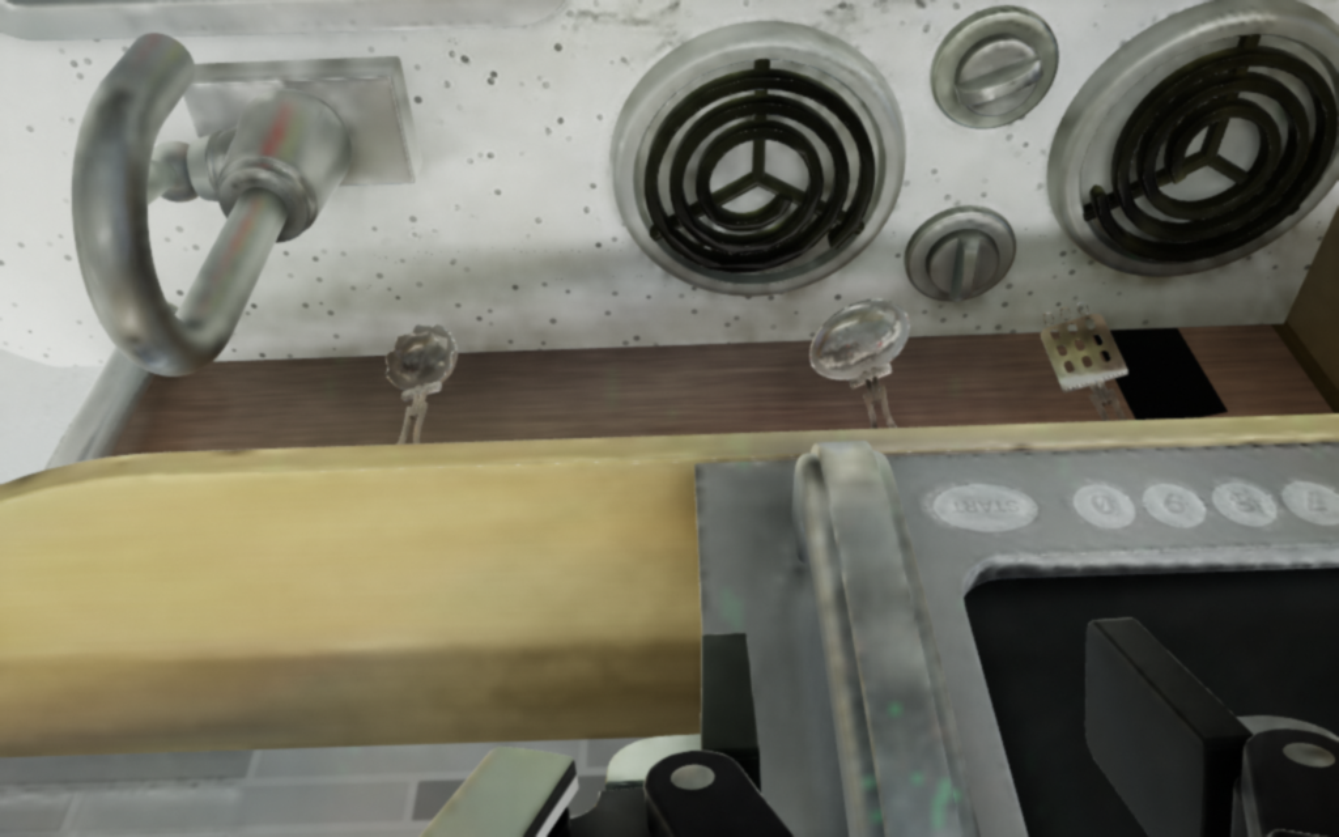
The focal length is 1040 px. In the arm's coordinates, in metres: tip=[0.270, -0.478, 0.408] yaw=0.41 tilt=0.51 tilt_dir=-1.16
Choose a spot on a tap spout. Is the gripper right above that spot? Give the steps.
Tap spout: at (110, 232)
Going straight down, the gripper lands: above the picture
Gap right in the picture ~ -0.189 m
Gap up in the picture ~ -0.005 m
Picture right, in the arm's axes = (cos(yaw), sin(yaw)) = (cos(0.41), sin(0.41)) = (0.917, 0.399)
Picture up, in the arm's axes = (-sin(yaw), cos(yaw)) = (-0.399, 0.917)
Move = gap right * picture right + gap up * picture up = -0.189 * (0.917, 0.399) + (-0.005) * (-0.399, 0.917) = (-0.171, -0.080) m
Goal = tip + move = (0.270, -0.478) + (-0.171, -0.080) = (0.099, -0.558) m
Length of the move = sqrt((-0.171)**2 + (-0.080)**2) = 0.189 m
Lined up (within 0.02 m)? 0.189 >= 0.02, so no
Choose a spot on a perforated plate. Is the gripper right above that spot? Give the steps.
Perforated plate: at (1095, 372)
Going straight down, the gripper lands: above the picture
Gap right in the picture ~ 0.138 m
Gap up in the picture ~ -0.157 m
Picture right, in the arm's axes = (cos(yaw), sin(yaw)) = (cos(0.41), sin(0.41)) = (0.917, 0.399)
Picture up, in the arm's axes = (-sin(yaw), cos(yaw)) = (-0.399, 0.917)
Move = gap right * picture right + gap up * picture up = 0.138 * (0.917, 0.399) + (-0.157) * (-0.399, 0.917) = (0.189, -0.089) m
Goal = tip + move = (0.270, -0.478) + (0.189, -0.089) = (0.459, -0.567) m
Length of the move = sqrt(0.189**2 + (-0.089)**2) = 0.209 m
Lined up (within 0.02 m)? 0.209 >= 0.02, so no
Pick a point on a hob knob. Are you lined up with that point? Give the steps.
Hob knob: at (959, 254)
Going straight down, the gripper lands: above the picture
Gap right in the picture ~ 0.098 m
Gap up in the picture ~ -0.149 m
Picture right, in the arm's axes = (cos(yaw), sin(yaw)) = (cos(0.41), sin(0.41)) = (0.917, 0.399)
Picture up, in the arm's axes = (-sin(yaw), cos(yaw)) = (-0.399, 0.917)
Move = gap right * picture right + gap up * picture up = 0.098 * (0.917, 0.399) + (-0.149) * (-0.399, 0.917) = (0.149, -0.098) m
Goal = tip + move = (0.270, -0.478) + (0.149, -0.098) = (0.419, -0.576) m
Length of the move = sqrt(0.149**2 + (-0.098)**2) = 0.178 m
Lined up (within 0.02 m)? 0.178 >= 0.02, so no
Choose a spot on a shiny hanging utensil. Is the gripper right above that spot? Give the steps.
Shiny hanging utensil: at (878, 322)
Going straight down, the gripper lands: above the picture
Gap right in the picture ~ 0.049 m
Gap up in the picture ~ -0.146 m
Picture right, in the arm's axes = (cos(yaw), sin(yaw)) = (cos(0.41), sin(0.41)) = (0.917, 0.399)
Picture up, in the arm's axes = (-sin(yaw), cos(yaw)) = (-0.399, 0.917)
Move = gap right * picture right + gap up * picture up = 0.049 * (0.917, 0.399) + (-0.146) * (-0.399, 0.917) = (0.103, -0.114) m
Goal = tip + move = (0.270, -0.478) + (0.103, -0.114) = (0.373, -0.592) m
Length of the move = sqrt(0.103**2 + (-0.114)**2) = 0.154 m
Lined up (within 0.02 m)? 0.154 >= 0.02, so no
